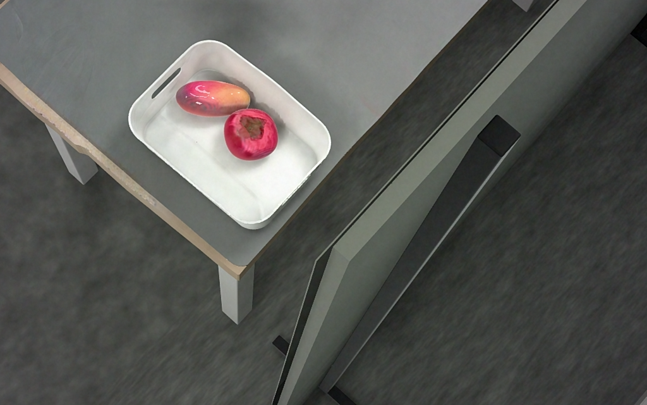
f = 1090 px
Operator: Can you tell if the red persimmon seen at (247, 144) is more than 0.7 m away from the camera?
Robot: Yes.
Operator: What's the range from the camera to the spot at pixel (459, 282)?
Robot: 2.57 m or so.
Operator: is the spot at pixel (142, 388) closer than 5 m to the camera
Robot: Yes.
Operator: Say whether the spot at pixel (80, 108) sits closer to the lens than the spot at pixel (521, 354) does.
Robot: Yes.
